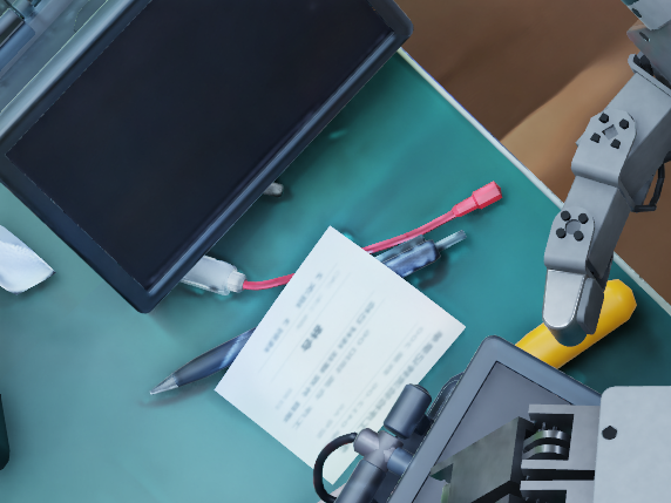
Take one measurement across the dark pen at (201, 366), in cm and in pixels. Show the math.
Physical size: about 4.5 cm
Opposite edges: (150, 393), (244, 345)
Apparent size = sqrt((244 - 150)^2 + (393 - 345)^2) = 106 px
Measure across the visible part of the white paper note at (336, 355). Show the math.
Physical size: about 8.4 cm
Opposite edges: (274, 437), (398, 275)
Apparent size = sqrt((398 - 274)^2 + (437 - 275)^2) = 204 px
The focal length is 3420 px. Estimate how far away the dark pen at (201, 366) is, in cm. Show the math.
Distance from the camera = focal length * physical size / apparent size = 3420 * 4.5 / 106 = 145.2 cm
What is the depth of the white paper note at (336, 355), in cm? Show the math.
Distance from the camera = focal length * physical size / apparent size = 3420 * 8.4 / 204 = 140.8 cm
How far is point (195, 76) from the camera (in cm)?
136.0
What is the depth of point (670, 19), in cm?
125.5
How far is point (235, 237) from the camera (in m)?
1.445
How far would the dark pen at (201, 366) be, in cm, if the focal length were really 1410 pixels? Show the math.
Distance from the camera = focal length * physical size / apparent size = 1410 * 4.5 / 106 = 59.9 cm
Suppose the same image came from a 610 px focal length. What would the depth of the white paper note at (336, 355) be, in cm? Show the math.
Distance from the camera = focal length * physical size / apparent size = 610 * 8.4 / 204 = 25.1 cm
